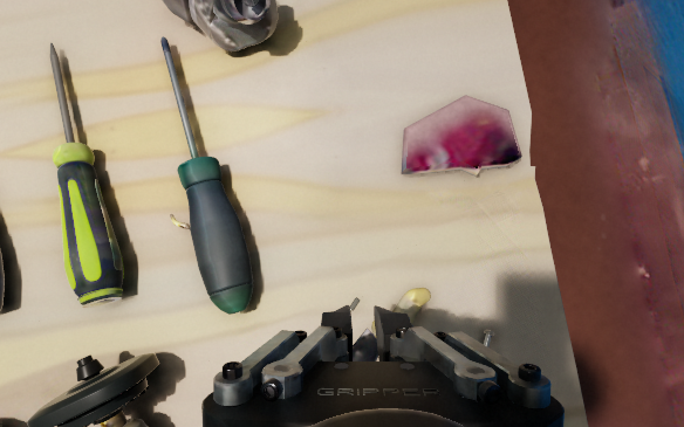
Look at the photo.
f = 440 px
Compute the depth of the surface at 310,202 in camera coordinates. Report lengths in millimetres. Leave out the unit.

339

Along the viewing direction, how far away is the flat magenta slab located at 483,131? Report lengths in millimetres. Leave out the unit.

336

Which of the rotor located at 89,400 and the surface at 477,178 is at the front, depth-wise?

rotor located at 89,400

